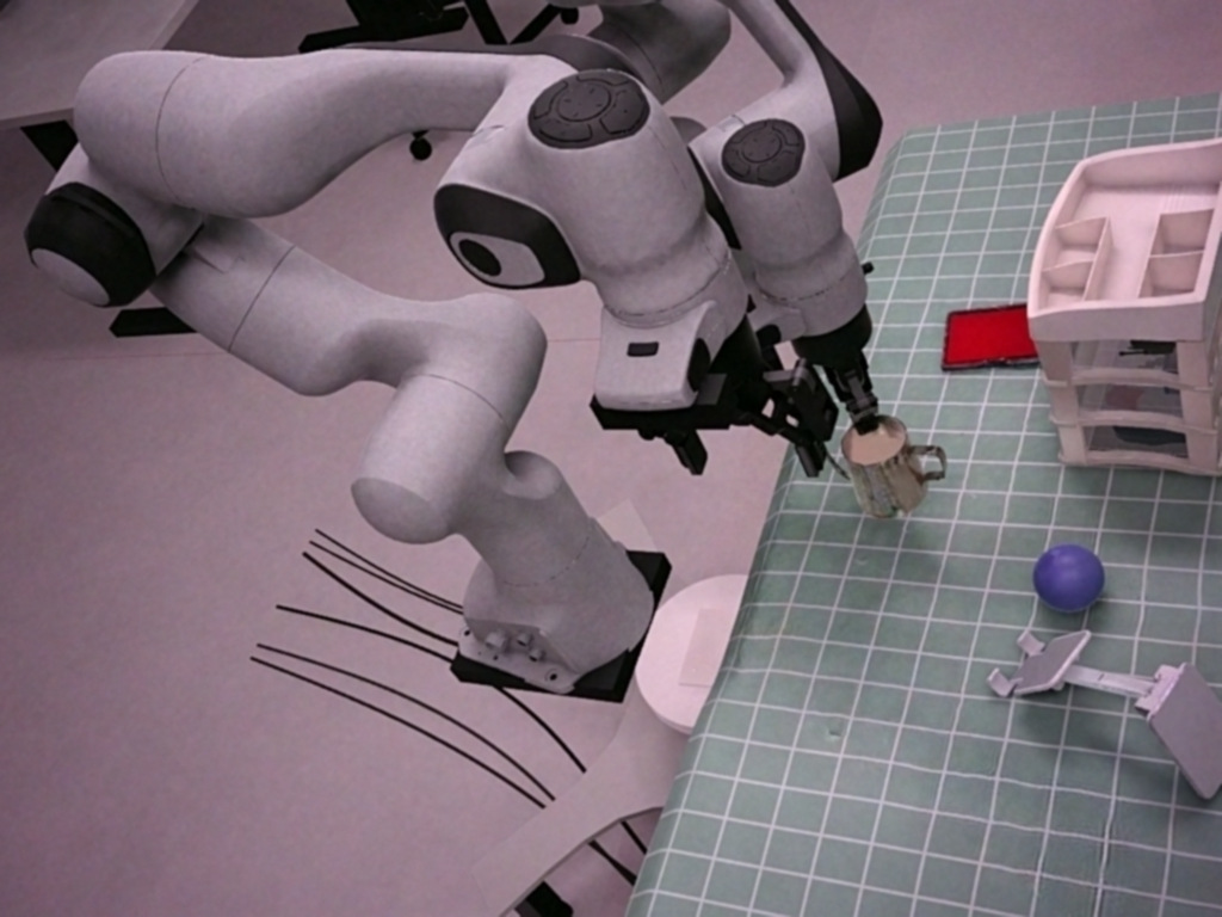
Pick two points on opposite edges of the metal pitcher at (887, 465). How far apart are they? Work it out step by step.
True size: about 10.0 cm
Edge pixels: (847, 429), (924, 498)
Apparent size = sqrt((924 - 847)^2 + (498 - 429)^2) = 103 px
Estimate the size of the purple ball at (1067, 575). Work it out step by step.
True size: about 6.2 cm
Edge pixels: (1044, 552), (1094, 602)
Apparent size = sqrt((1094 - 1044)^2 + (602 - 552)^2) = 71 px
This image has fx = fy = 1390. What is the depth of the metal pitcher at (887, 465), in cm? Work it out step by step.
Distance = focal length * true size / apparent size = 1390 * 10.0 / 103 = 135.0 cm
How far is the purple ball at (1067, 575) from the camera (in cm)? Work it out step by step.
Distance = focal length * true size / apparent size = 1390 * 6.2 / 71 = 121.4 cm
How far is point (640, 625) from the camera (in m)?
1.434
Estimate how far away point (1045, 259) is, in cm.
130.1
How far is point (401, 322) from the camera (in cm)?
120.1
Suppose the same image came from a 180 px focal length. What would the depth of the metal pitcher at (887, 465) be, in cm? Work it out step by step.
Distance = focal length * true size / apparent size = 180 * 10.0 / 103 = 17.5 cm
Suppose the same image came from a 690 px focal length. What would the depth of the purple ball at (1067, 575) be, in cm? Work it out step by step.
Distance = focal length * true size / apparent size = 690 * 6.2 / 71 = 60.3 cm
